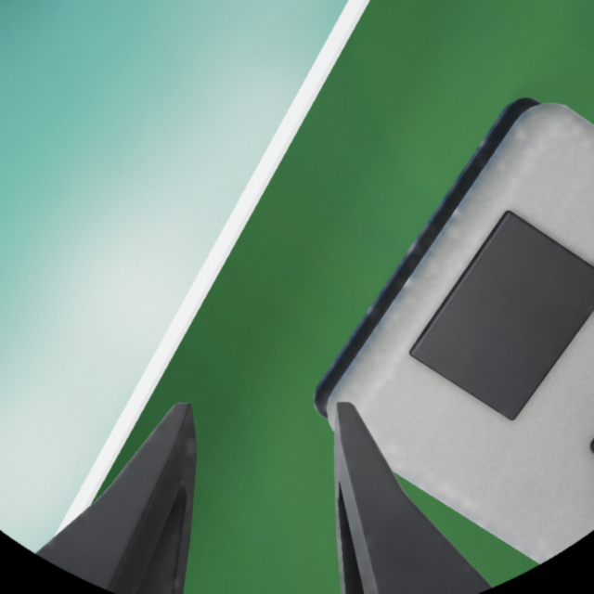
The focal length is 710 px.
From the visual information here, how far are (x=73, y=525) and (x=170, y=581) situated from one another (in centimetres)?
3.2

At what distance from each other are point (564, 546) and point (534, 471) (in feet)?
0.341

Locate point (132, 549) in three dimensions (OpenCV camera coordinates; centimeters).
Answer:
(-2.2, 3.3, 9.3)

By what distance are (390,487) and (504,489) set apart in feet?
2.638

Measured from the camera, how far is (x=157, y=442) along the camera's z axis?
0.390 feet

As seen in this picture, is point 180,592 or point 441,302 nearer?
point 180,592

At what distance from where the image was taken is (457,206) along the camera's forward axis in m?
0.886

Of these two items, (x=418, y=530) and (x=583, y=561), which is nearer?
(x=583, y=561)

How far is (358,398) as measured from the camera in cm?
83.7

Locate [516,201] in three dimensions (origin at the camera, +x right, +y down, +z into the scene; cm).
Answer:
(24.8, -10.7, 79.8)

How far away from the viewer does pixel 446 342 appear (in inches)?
32.07

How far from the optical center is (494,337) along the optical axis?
32.01 inches

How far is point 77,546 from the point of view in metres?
0.091

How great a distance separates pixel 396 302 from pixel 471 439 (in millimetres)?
185

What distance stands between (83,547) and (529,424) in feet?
2.662

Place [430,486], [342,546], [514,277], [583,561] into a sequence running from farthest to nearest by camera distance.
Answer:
[430,486]
[514,277]
[342,546]
[583,561]

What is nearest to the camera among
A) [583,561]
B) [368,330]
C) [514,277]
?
[583,561]

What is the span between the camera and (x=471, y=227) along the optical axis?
80.9 cm

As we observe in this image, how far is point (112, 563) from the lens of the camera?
8.8cm

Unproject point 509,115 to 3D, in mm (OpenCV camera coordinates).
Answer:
(263, -225, 877)

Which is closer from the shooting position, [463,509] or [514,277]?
[514,277]

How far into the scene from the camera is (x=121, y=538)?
93 mm
